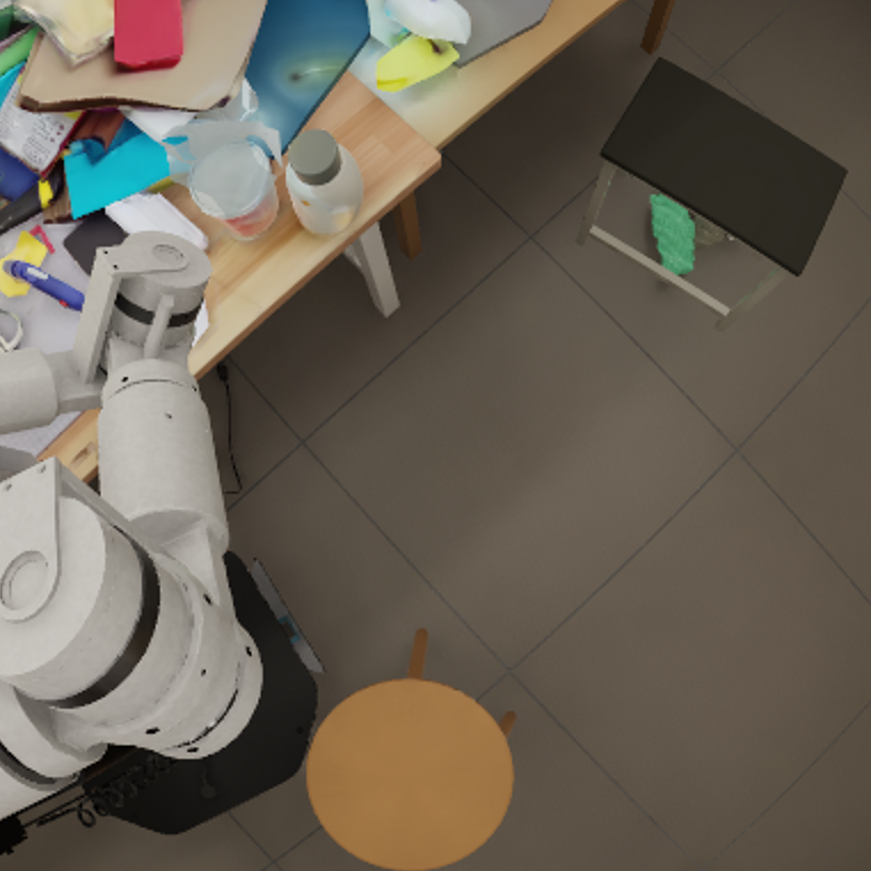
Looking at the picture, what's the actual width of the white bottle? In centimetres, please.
8.5
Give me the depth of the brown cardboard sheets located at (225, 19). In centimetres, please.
98.2
